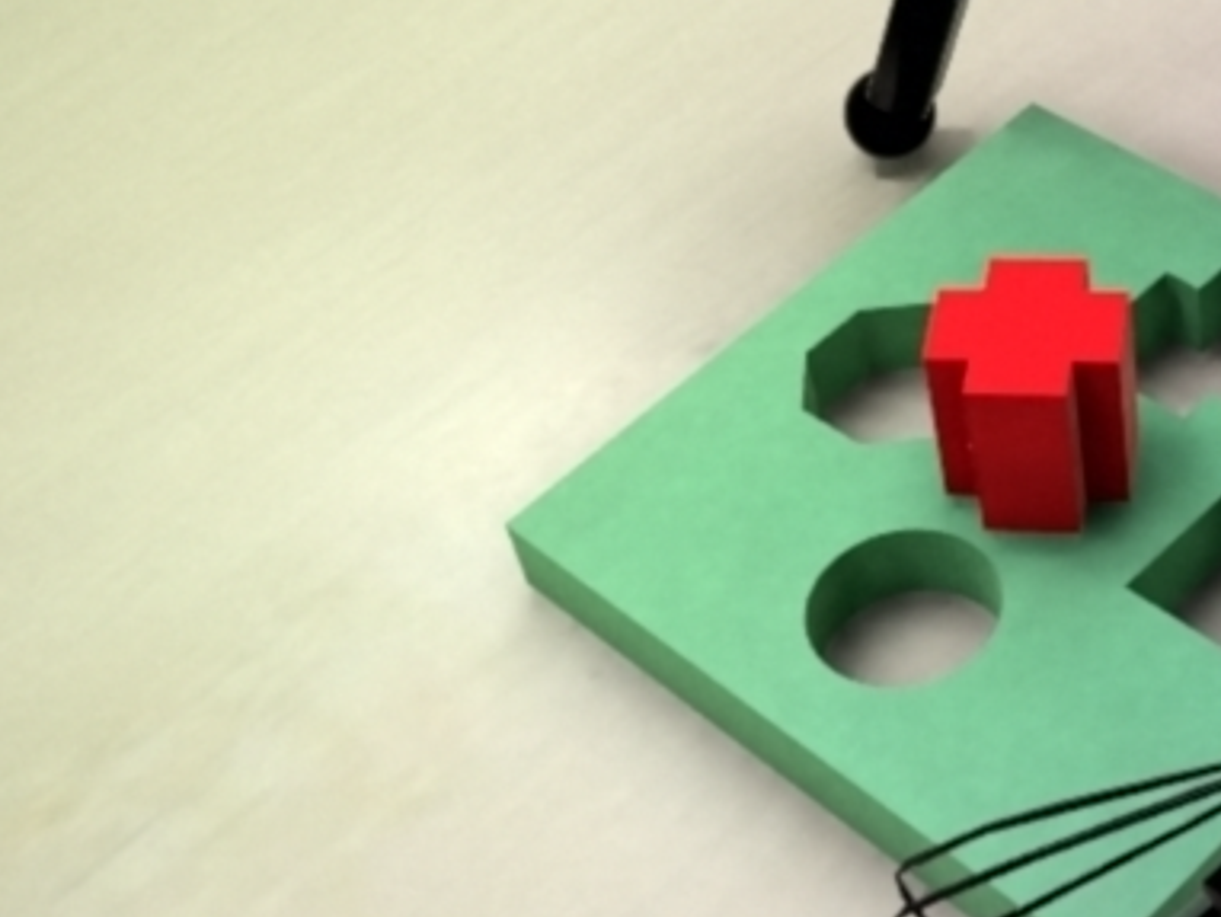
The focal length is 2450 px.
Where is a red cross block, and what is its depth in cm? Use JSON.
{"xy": [1072, 436], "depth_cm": 48.6}
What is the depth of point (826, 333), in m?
0.560
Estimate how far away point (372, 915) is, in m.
0.504
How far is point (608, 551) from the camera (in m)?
0.528
